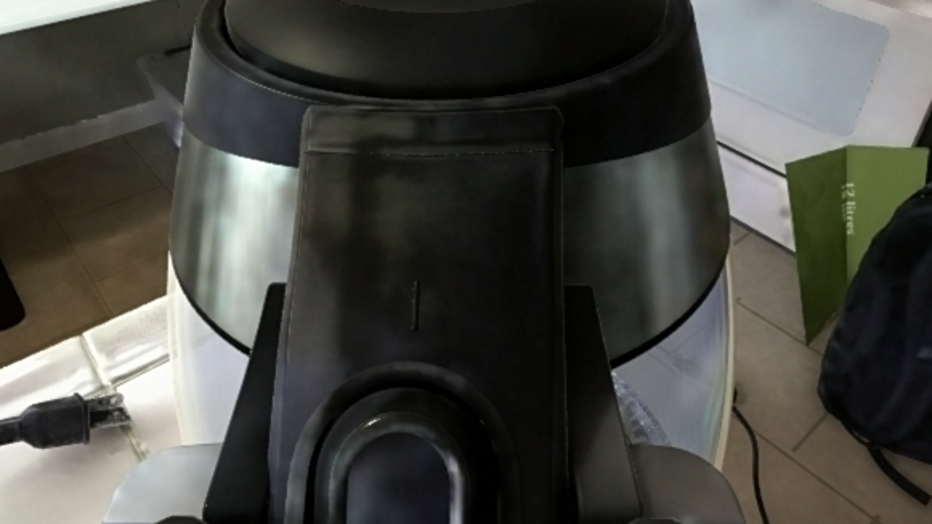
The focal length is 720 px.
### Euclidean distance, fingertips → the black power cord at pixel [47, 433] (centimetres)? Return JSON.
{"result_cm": 31.7}

